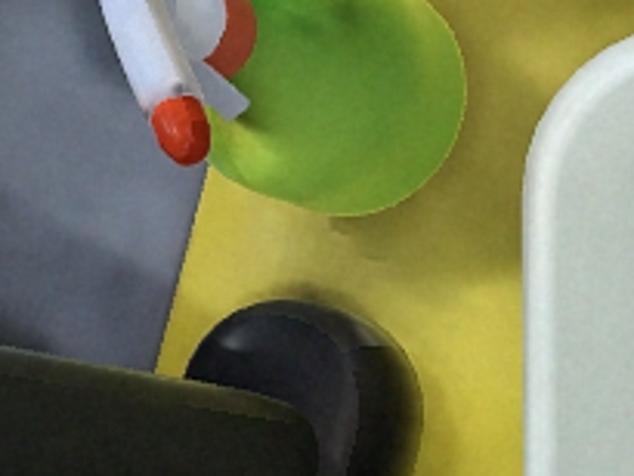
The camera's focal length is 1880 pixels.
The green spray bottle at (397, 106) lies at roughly 23.5 in from the camera.
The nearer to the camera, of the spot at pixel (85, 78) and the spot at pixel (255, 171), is the spot at pixel (255, 171).
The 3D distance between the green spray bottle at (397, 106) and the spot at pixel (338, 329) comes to 3.1 in.
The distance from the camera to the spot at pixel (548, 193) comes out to 19.0 in.
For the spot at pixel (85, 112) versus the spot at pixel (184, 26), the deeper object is the spot at pixel (85, 112).
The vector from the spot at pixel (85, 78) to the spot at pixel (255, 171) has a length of 6.1 in.
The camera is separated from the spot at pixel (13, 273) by 28.7 in.
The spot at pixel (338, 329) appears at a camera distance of 24.6 in.
